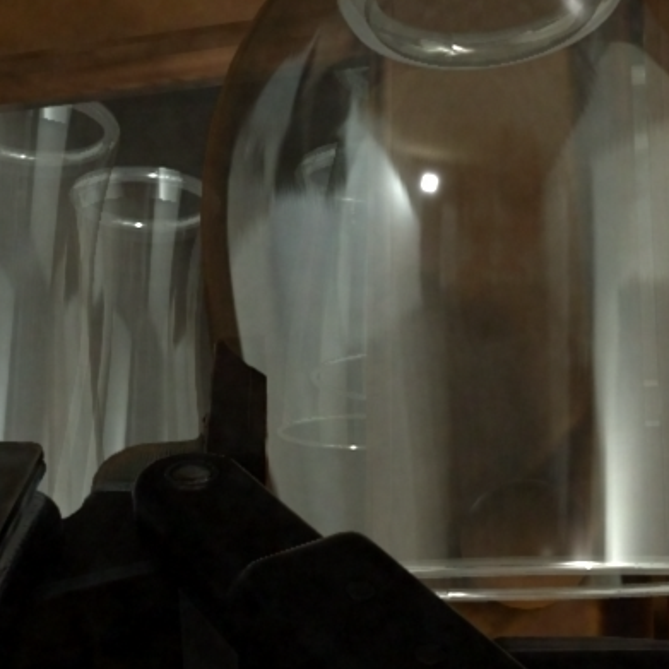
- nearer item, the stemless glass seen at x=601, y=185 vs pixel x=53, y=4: The stemless glass seen at x=601, y=185.
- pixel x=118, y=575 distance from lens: 10.8 cm.
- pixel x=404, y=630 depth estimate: 8.4 cm.
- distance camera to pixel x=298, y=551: 9.4 cm.
